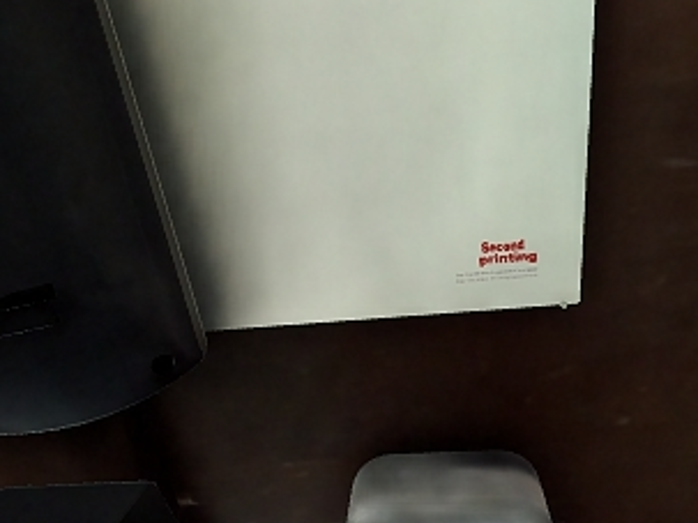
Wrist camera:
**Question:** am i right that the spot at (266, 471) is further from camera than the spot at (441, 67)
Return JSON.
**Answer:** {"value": true}

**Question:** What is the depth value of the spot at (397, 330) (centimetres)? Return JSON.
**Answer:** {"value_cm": 12.7}

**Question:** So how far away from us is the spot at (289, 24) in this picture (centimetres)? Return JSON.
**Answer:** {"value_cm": 9.8}

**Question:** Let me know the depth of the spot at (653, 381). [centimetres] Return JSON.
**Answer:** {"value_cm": 12.0}

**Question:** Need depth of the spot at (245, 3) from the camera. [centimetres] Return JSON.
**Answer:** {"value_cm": 9.8}

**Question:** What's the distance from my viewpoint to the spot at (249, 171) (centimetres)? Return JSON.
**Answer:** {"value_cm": 11.1}

